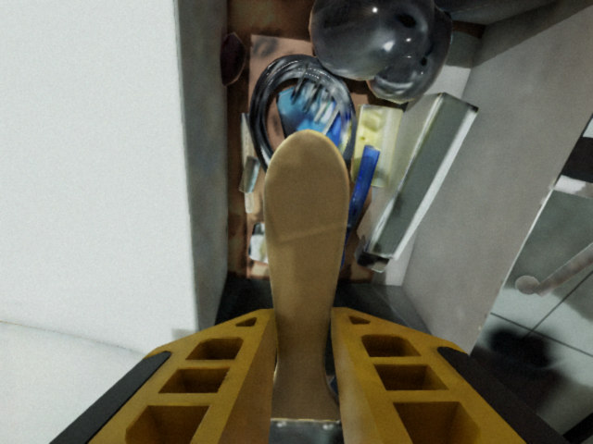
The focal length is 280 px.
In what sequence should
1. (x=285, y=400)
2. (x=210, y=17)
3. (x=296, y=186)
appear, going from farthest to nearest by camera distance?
(x=210, y=17) → (x=285, y=400) → (x=296, y=186)

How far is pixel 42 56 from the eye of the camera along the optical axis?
0.131m

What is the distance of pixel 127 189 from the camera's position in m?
0.147

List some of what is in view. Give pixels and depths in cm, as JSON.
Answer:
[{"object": "long grey box", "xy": [421, 154], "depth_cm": 19.7}]

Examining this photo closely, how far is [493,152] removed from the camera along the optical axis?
188mm

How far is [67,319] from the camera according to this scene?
193mm

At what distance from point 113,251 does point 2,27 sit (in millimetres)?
117

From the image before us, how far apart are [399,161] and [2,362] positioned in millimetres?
302

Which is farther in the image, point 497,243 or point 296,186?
point 497,243

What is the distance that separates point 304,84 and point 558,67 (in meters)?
0.146

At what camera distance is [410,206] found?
0.699ft

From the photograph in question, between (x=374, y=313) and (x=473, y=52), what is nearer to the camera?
(x=473, y=52)

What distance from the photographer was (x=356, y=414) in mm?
58

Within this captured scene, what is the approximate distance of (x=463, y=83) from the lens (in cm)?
22.1

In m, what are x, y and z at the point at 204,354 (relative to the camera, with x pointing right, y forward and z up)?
(-0.023, 0.071, -0.034)

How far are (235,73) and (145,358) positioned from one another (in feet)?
0.611

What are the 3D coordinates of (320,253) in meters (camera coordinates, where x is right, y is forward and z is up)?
(0.007, 0.080, -0.009)

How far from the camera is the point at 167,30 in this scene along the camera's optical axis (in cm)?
11.4
